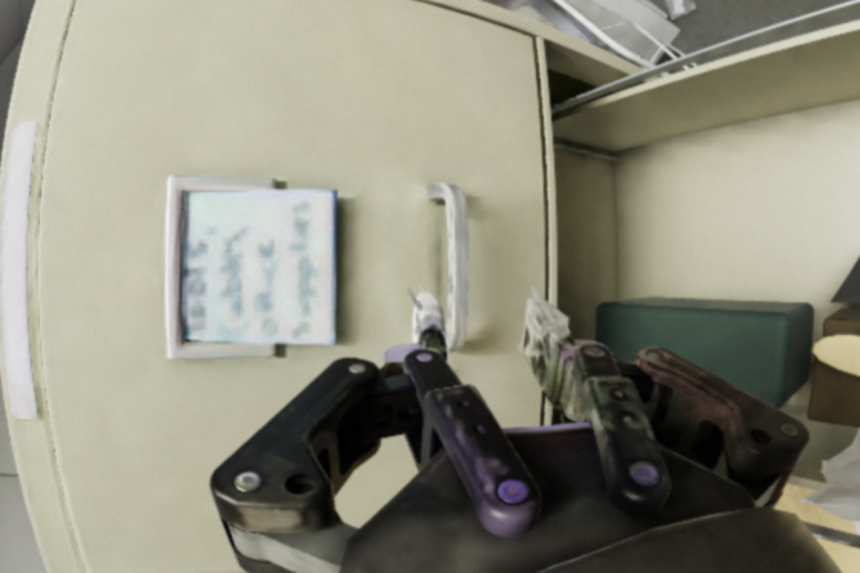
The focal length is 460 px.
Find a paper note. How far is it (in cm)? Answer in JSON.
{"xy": [263, 237], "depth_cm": 21.6}
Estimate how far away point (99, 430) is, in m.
0.180
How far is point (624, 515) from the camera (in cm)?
6.5
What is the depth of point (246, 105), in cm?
21.8
